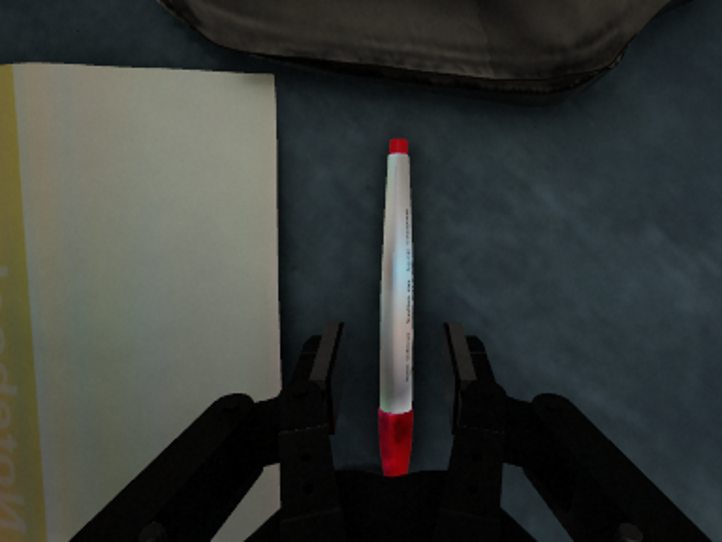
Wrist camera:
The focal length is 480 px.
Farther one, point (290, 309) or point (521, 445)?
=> Of point (290, 309) and point (521, 445), the more remote from the camera is point (290, 309).
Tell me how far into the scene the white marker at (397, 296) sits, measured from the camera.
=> The estimated depth of the white marker at (397, 296) from the camera is 19.7 cm.
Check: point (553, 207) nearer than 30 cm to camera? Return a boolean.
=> true
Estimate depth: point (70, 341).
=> The estimated depth of point (70, 341) from the camera is 20.8 cm.
